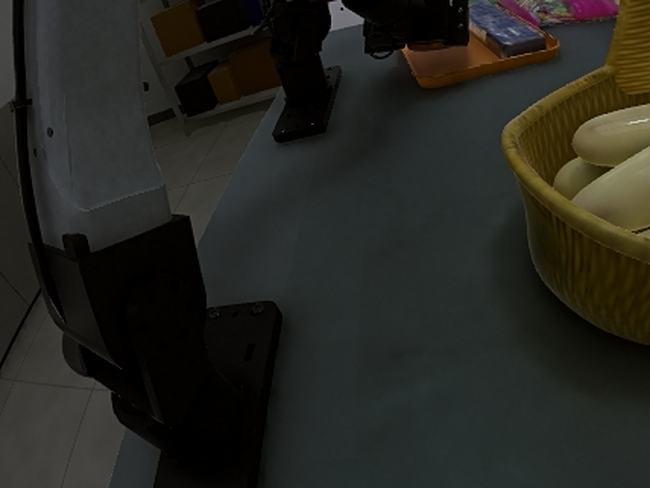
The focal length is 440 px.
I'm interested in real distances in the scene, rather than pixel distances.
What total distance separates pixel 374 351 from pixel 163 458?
159 mm

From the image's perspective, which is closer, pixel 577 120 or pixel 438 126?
pixel 577 120

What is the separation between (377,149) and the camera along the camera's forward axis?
0.456 m

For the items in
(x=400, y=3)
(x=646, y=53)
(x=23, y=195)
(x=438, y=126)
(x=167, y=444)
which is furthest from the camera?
(x=438, y=126)

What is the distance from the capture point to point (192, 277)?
0.677 feet

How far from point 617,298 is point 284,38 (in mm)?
501

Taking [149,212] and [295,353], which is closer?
[149,212]

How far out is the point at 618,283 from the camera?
0.162 metres

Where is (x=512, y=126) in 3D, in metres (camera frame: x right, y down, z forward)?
(0.110, -0.069, 0.234)

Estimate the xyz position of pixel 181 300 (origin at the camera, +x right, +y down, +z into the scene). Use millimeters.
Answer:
(-65, 26, 191)

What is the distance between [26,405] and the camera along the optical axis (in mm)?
1464

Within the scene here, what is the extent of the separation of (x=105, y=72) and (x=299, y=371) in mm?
214

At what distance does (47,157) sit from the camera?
0.515ft

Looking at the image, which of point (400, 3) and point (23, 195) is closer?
point (23, 195)

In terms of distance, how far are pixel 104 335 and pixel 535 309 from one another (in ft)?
0.793

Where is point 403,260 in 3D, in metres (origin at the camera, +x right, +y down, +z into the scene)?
(0.059, 0.013, 0.328)

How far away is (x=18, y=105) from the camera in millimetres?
148

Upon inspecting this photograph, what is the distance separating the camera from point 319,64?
546mm

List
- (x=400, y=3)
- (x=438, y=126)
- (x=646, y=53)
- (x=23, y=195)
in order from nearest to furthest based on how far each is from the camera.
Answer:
(x=23, y=195), (x=646, y=53), (x=400, y=3), (x=438, y=126)

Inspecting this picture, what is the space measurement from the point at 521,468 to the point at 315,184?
0.330 m

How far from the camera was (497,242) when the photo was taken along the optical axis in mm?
306

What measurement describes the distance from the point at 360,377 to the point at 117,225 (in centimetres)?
17.1

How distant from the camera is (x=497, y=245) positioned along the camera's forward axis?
0.304 meters
